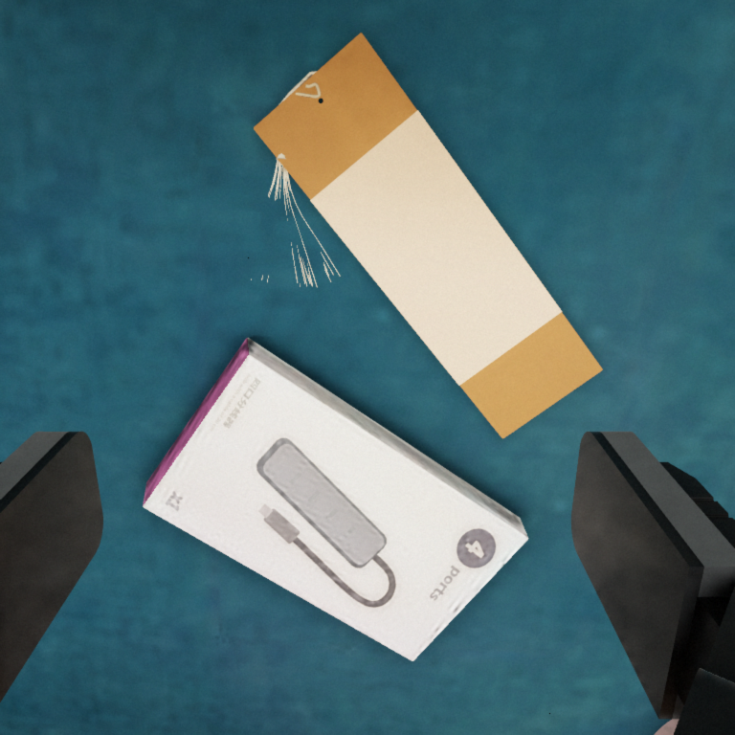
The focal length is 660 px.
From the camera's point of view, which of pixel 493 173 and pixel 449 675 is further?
pixel 449 675

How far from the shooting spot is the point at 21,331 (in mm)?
354

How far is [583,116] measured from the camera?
321 millimetres

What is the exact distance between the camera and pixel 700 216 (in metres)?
0.338

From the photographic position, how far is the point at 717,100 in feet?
1.048

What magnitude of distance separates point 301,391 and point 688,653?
279 mm

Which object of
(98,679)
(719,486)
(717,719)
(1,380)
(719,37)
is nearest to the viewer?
(717,719)

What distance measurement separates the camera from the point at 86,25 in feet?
1.001

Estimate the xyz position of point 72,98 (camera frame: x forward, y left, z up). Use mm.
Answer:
(315, 142, 129)

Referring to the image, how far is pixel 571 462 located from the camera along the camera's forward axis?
1.263ft

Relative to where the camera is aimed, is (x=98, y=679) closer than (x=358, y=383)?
No

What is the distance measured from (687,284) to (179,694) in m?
0.406

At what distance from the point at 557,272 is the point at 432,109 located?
10.6 cm

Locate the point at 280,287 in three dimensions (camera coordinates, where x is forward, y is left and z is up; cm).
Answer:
(34.8, 4.6, 4.2)

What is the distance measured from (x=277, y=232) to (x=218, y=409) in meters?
0.097

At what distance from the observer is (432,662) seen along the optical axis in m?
0.433

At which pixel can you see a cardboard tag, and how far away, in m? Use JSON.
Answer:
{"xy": [421, 189], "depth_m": 0.329}

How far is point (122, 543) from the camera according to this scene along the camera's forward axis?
15.72 inches
